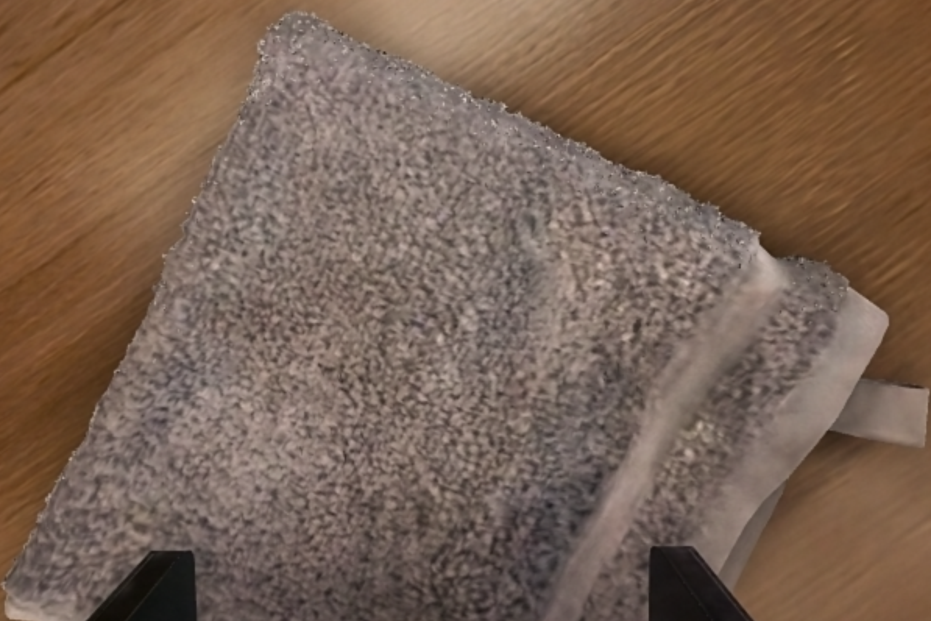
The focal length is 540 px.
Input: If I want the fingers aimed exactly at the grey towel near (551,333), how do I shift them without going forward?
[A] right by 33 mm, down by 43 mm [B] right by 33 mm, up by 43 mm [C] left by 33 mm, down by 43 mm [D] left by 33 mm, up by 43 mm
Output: B
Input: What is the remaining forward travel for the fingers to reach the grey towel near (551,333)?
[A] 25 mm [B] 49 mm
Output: A
